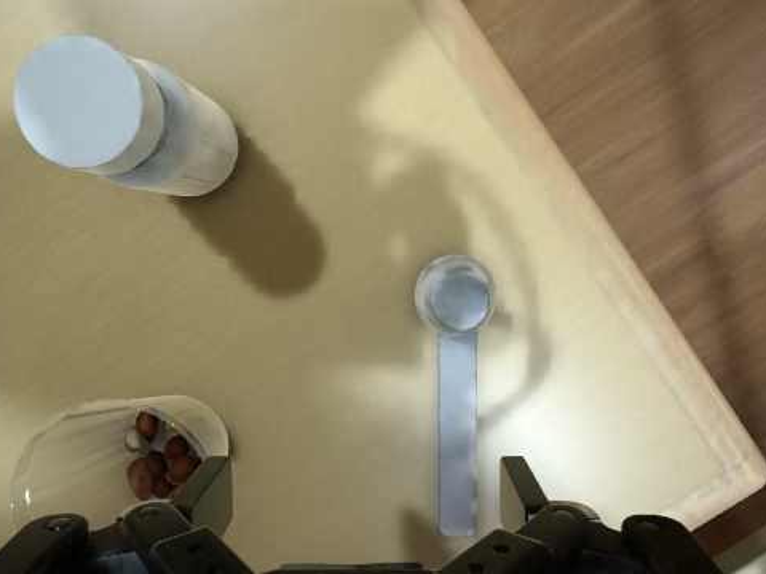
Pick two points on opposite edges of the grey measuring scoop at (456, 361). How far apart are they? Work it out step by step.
Physical span ≈ 14.7 cm
Opposite edges: (456, 255), (456, 537)
Span in pixels = 537 - 255 = 282 px
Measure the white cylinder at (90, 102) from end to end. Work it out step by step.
Physical span ≈ 4.4 cm
Opposite edges: (59, 165), (118, 47)
Span in pixels = √((118 - 59)² + (165 - 47)²) = 132 px
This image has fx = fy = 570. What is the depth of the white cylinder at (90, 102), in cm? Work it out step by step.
Distance = focal length × physical span / span in pixels = 570 × 4.4 / 132 = 19.0 cm
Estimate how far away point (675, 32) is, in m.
1.007
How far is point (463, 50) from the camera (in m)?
0.278
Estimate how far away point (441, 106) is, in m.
0.281
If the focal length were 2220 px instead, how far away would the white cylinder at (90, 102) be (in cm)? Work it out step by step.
Distance = focal length × physical span / span in pixels = 2220 × 4.4 / 132 = 74.0 cm
